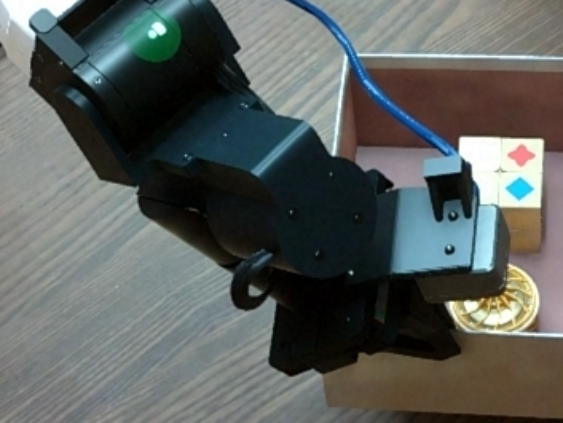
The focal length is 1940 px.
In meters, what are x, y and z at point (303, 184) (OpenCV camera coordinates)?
(0.010, -0.012, 0.866)

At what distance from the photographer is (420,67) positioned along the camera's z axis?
1.150 m

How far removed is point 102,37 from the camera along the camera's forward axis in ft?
2.937

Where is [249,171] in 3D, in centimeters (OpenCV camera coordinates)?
(-1.4, -1.8, 85.6)

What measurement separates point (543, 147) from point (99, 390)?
0.315m

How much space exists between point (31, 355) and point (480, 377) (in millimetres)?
317

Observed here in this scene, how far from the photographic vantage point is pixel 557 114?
1172 millimetres

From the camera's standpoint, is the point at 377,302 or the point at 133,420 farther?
the point at 133,420

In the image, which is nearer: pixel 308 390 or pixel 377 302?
pixel 377 302

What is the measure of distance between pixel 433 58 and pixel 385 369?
0.193 metres

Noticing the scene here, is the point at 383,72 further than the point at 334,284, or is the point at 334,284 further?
the point at 383,72

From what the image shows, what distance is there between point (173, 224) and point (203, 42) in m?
0.090

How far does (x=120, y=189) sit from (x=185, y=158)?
0.418 metres

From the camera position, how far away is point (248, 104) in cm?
90.6

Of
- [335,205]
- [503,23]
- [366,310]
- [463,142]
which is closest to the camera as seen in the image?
[335,205]

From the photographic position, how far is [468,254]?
3.062 feet

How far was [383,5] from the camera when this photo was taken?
137.4 cm

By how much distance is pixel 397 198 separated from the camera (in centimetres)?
97.0

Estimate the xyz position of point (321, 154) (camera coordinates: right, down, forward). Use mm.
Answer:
(18, -26, 870)

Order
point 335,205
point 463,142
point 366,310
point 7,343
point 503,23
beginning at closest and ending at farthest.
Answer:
point 335,205
point 366,310
point 463,142
point 7,343
point 503,23

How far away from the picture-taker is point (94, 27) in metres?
0.903

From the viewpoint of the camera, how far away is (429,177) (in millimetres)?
942

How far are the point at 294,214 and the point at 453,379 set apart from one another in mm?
246
